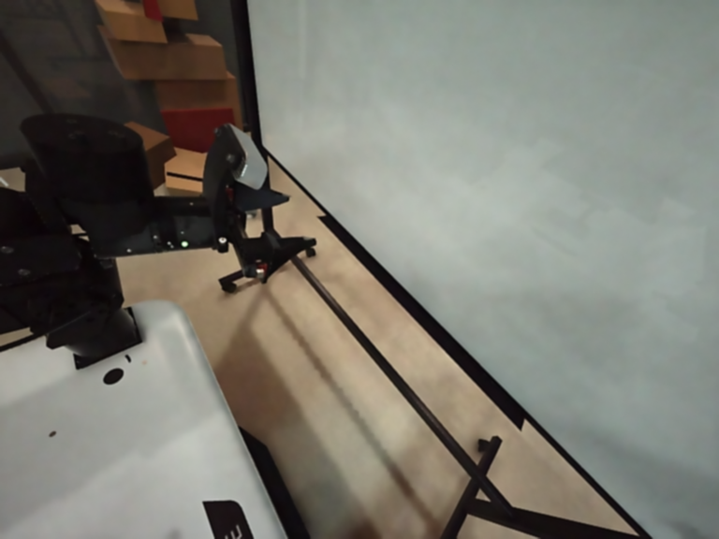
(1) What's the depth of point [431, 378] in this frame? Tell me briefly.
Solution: Point [431, 378] appears at a camera distance of 111.6 cm.
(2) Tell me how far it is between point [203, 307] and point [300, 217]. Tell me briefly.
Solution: The vector from point [203, 307] to point [300, 217] has a length of 78.4 cm.
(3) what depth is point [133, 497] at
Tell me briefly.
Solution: In camera coordinates, point [133, 497] has a depth of 23.6 cm.
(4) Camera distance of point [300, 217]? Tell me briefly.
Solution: The range from the camera to point [300, 217] is 159.9 cm.
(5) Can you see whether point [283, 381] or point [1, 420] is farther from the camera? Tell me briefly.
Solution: Of point [283, 381] and point [1, 420], the one farther from the camera is point [283, 381].
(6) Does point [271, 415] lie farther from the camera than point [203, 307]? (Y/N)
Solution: N.
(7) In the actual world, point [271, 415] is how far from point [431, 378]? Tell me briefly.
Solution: A string stretched from point [271, 415] to point [431, 378] would measure 68.8 cm.
